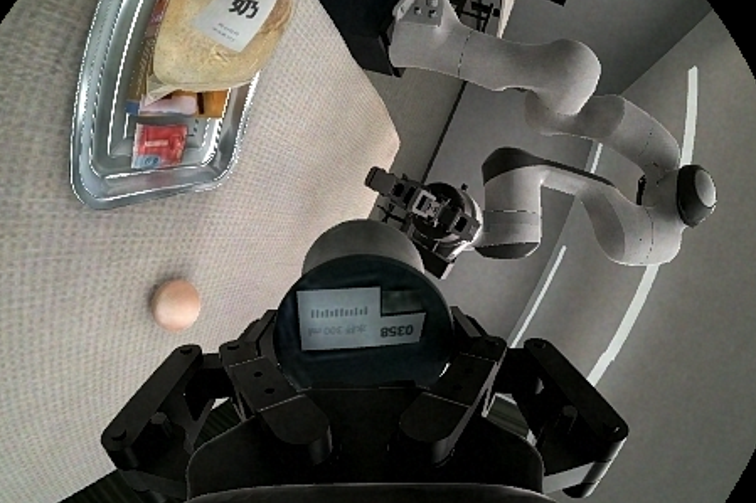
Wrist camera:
Query: Left or right: which way must the jaws travel to line up with the small red packet?
Result: Going by the photo, left.
Query: In the approach direction, what's the distance between the fingertips and the small red packet, in millimeters?
Result: Estimated 67mm.
Query: Figure out whether the metal tray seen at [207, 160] lies left or right of the hand.
Result: The metal tray? left.
Query: 290mm forward along the gripper axis — would that still leave it short of the metal tray? Answer yes or no.
Result: No
